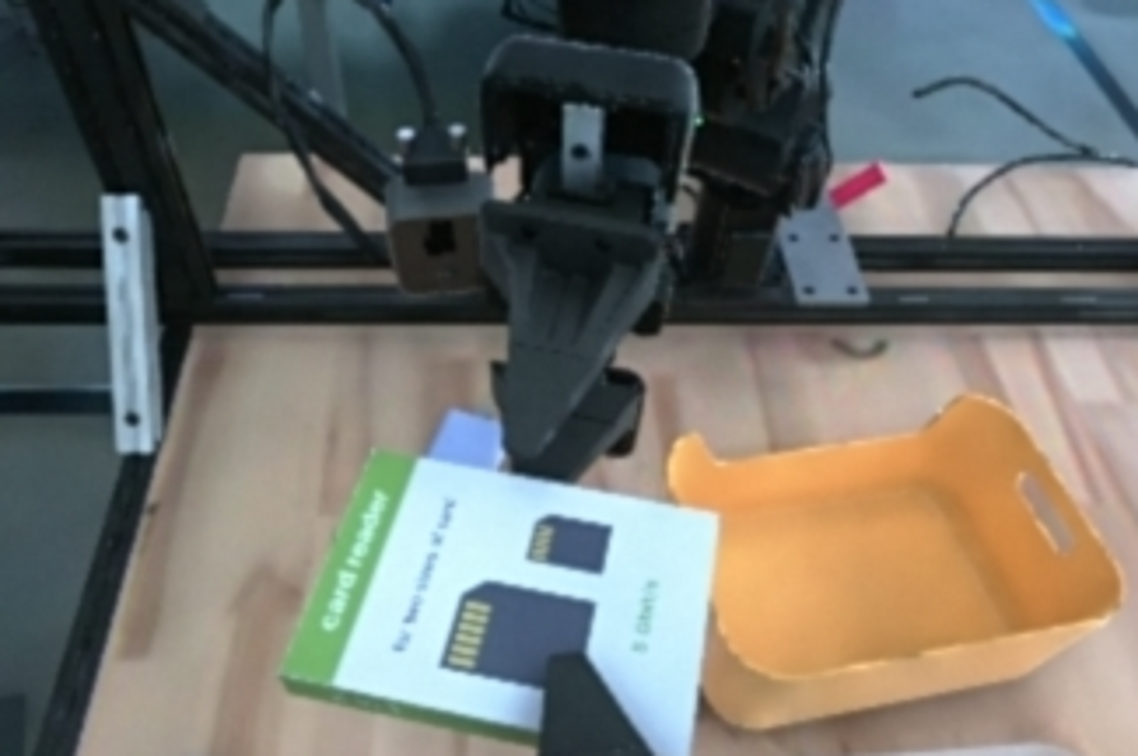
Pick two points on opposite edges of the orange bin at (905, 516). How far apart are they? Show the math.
Actual span ≈ 14.2 cm
Opposite edges: (872, 438), (924, 696)
Span in pixels = sqrt((924 - 872)^2 + (696 - 438)^2) = 263 px
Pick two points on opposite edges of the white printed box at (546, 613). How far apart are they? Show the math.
Actual span ≈ 11.2 cm
Opposite edges: (326, 565), (703, 648)
Span in pixels = sqrt((703 - 326)^2 + (648 - 565)^2) = 386 px
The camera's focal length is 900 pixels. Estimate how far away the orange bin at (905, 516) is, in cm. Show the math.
Distance = focal length * actual span / span in pixels = 900 * 14.2 / 263 = 48.6 cm
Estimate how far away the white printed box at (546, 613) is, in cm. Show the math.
Distance = focal length * actual span / span in pixels = 900 * 11.2 / 386 = 26.1 cm
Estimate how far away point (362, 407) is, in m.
0.563
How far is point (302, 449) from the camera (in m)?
0.541
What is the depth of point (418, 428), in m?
0.555
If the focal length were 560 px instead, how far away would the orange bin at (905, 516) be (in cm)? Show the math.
Distance = focal length * actual span / span in pixels = 560 * 14.2 / 263 = 30.2 cm
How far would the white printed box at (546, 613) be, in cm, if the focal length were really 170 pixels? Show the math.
Distance = focal length * actual span / span in pixels = 170 * 11.2 / 386 = 4.9 cm
